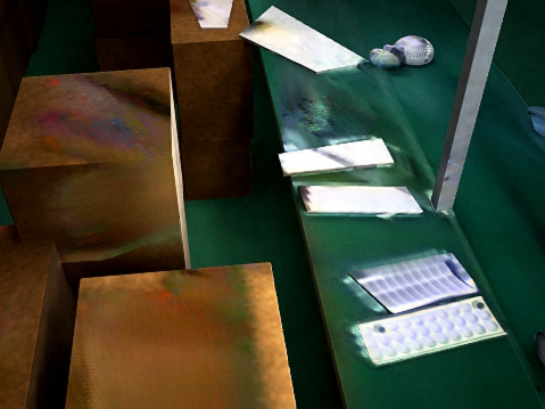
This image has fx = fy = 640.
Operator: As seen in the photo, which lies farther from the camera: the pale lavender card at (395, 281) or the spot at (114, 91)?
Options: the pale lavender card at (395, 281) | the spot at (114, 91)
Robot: the spot at (114, 91)
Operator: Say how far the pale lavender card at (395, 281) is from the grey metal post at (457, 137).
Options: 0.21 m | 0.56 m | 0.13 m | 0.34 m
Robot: 0.34 m
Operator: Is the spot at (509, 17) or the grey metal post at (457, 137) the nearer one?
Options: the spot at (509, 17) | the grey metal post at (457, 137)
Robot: the grey metal post at (457, 137)
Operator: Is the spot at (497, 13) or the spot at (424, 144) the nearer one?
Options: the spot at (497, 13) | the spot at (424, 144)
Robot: the spot at (497, 13)
